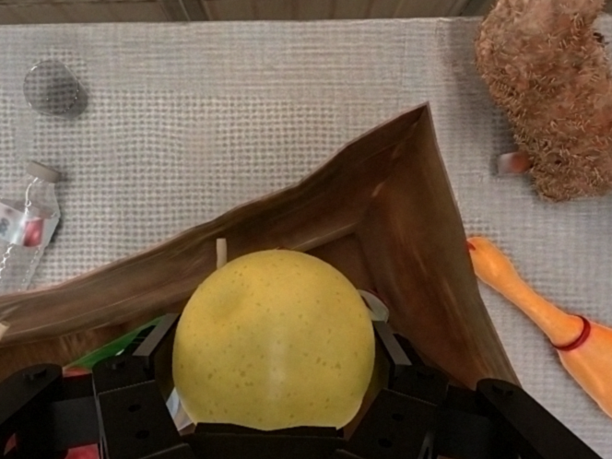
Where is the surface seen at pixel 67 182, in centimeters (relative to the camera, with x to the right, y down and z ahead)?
(-26.4, -5.2, 40.7)

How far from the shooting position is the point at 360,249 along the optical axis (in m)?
0.417

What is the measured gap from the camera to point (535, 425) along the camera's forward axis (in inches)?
3.39

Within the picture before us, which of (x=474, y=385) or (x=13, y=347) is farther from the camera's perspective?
(x=13, y=347)

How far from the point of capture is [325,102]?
42.3 cm

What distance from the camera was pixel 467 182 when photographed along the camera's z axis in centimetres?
42.6

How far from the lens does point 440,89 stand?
0.429m

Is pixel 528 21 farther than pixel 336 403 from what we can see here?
Yes

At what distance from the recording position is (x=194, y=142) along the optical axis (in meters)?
0.415

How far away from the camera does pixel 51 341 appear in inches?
11.47

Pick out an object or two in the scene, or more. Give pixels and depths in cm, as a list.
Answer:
- clear empty bottle [15, 222]: 35.3 cm
- brown plush toy [560, 77]: 30.2 cm
- clear container [40, 87]: 39.8 cm
- pear [250, 363]: 10.6 cm

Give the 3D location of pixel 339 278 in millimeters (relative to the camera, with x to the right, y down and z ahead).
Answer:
(11, 17, 130)

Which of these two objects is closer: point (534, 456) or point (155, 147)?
point (534, 456)

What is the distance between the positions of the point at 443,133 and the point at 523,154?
81mm

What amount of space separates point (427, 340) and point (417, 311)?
0.102 feet

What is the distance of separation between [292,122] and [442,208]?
0.297 m

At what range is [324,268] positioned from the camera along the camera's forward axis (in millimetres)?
131

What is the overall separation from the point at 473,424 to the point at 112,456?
0.276ft
